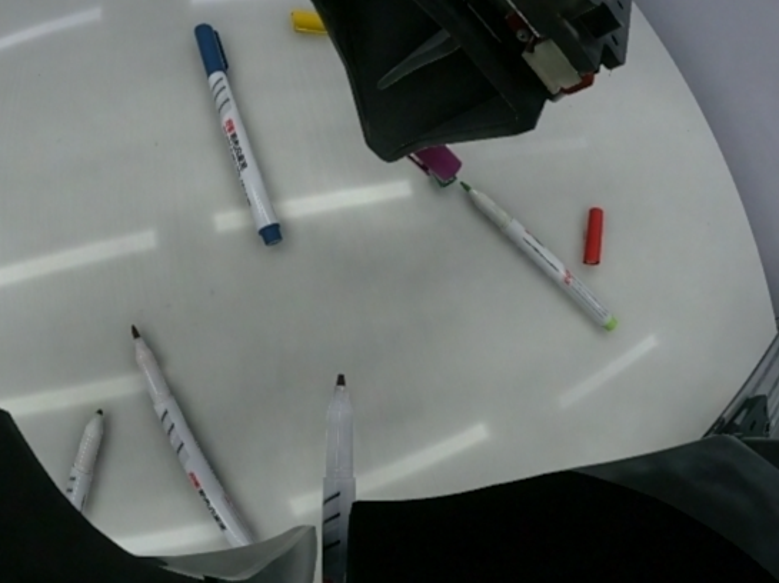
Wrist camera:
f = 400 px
Prompt: Up or down from the gripper's aim in the wrist cam: how far to the blue pen cap at 213,43?
A. 6.7 in up B. 6.7 in down
Response: A.

Prompt: Up or down from the gripper's aim in the wrist cam: how far to the red pen cap at 591,232?
A. 2.3 in up B. 2.3 in down
Response: A.

Prompt: How far is it from the fingertips to the pen at 172,429?
A. 1.8 in B. 0.5 in C. 0.9 in D. 3.4 in
Response: D.

Prompt: Should the hand be moved left or right to match up with the blue pen cap at 213,43?
A. right B. left
Response: B.

Prompt: How deep is the blue pen cap at 213,43 relative to the fingertips, in the gripper's pointing direction?
A. 3.1 in B. 5.3 in
Response: B.

